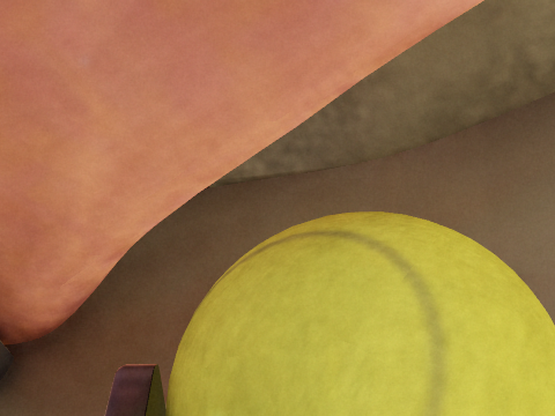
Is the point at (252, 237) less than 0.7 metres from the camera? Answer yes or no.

Yes

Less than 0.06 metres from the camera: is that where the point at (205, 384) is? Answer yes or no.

No

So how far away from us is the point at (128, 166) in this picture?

Maybe 0.220 metres.

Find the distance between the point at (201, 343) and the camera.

0.118 metres, roughly.

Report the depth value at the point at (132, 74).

Around 0.193 metres.

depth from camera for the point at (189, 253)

I'd estimate 0.358 metres.

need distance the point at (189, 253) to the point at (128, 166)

Estimated: 0.141 metres.

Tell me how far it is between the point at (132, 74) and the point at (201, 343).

Around 0.094 metres, point to point.

